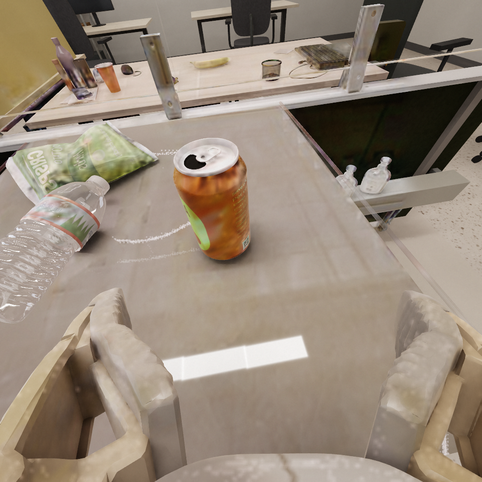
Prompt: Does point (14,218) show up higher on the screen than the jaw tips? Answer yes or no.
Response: yes

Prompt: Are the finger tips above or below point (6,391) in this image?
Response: above

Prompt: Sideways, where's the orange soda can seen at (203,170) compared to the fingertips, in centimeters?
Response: 4.0 cm left

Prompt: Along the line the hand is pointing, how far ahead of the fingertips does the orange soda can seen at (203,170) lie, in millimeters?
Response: about 59 mm

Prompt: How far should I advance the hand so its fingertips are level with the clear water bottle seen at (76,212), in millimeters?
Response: about 136 mm

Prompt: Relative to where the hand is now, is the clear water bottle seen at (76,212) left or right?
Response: left

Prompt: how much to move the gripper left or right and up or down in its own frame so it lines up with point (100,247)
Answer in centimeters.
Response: 20.0 cm left; 1.8 cm down

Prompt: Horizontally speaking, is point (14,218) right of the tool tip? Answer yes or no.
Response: no

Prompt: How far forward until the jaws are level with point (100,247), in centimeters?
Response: about 15.1 cm

